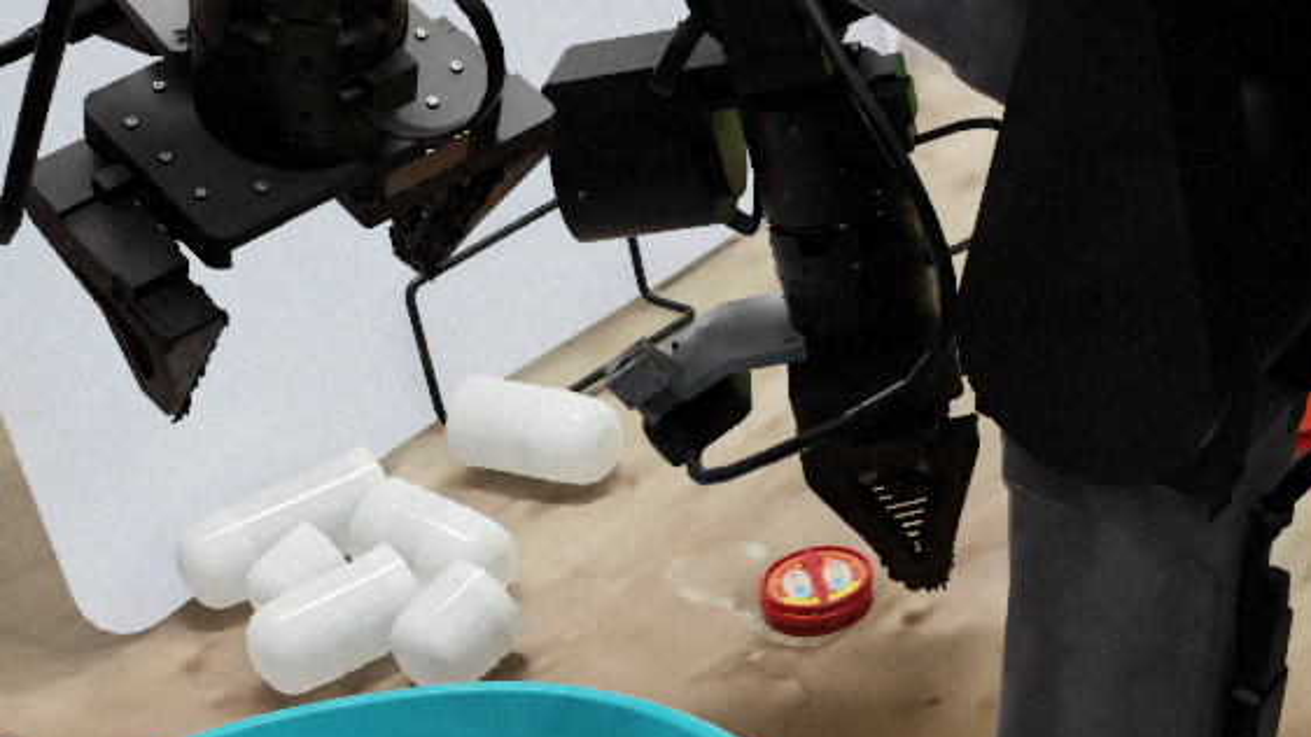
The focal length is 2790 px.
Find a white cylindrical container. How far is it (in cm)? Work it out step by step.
Pixel: (582, 446)
Endpoints: (532, 428), (620, 450)
Span in the image = sqrt((620 - 532)^2 + (450 - 428)^2) = 91 px
Physical span ≈ 4.4 cm
Distance from the camera = focal length * physical span / span in the image = 2790 * 4.4 / 91 = 134.9 cm
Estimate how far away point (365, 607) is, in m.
1.23
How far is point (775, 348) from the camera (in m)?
1.06
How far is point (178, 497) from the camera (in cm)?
131.0
